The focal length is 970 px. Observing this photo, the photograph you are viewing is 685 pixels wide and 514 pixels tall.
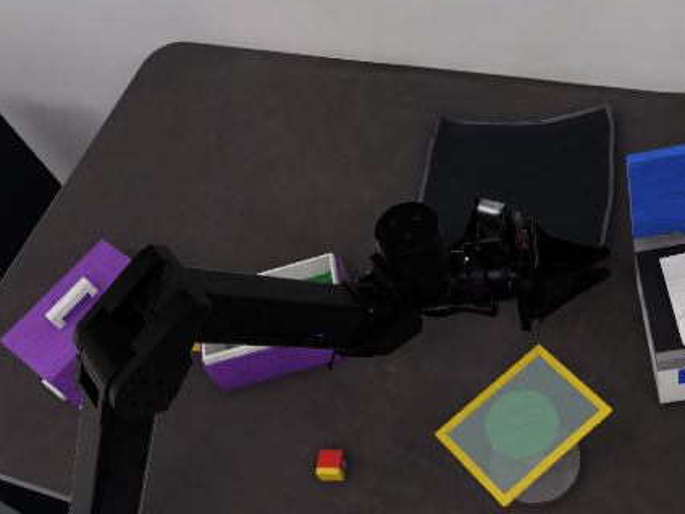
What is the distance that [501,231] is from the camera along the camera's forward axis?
3.298 feet

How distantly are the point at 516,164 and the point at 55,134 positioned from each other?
115.5 centimetres

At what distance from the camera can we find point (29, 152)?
182.6 centimetres

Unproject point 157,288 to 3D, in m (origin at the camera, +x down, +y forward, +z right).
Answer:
(0.027, 0.833, -0.153)

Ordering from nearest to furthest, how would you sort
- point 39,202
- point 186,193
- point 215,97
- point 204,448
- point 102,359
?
point 102,359
point 204,448
point 186,193
point 215,97
point 39,202

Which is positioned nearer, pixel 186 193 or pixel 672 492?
pixel 672 492

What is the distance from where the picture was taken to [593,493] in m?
0.968

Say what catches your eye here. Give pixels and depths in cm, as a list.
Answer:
- pane (488, 440): 92.7 cm

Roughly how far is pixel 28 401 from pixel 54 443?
81mm

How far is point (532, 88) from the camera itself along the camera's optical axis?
4.309 feet

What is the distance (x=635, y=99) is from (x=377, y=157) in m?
0.348

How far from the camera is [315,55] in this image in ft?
4.852

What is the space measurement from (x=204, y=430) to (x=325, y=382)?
6.07 inches

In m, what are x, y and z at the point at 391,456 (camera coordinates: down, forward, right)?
(0.220, 1.064, 0.054)

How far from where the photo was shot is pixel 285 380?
3.821 ft

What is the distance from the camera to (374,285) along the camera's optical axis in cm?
97.2

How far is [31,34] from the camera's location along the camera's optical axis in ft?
5.830

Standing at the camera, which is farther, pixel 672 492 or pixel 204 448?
pixel 204 448
